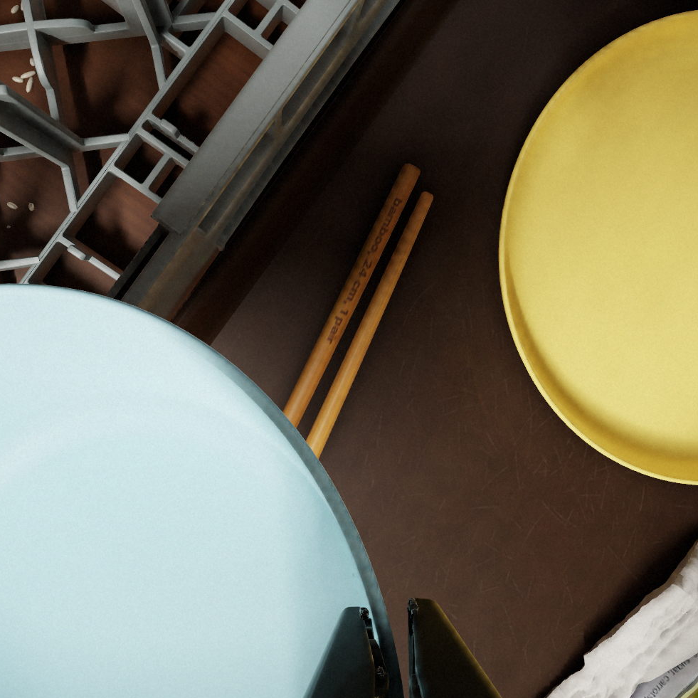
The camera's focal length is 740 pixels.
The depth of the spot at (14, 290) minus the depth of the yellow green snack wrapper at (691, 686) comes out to -19.0 centimeters.
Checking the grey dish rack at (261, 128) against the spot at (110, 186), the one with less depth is the grey dish rack at (261, 128).
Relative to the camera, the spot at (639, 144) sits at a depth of 29.4 centimeters.
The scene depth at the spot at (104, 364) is 12.9 centimeters.
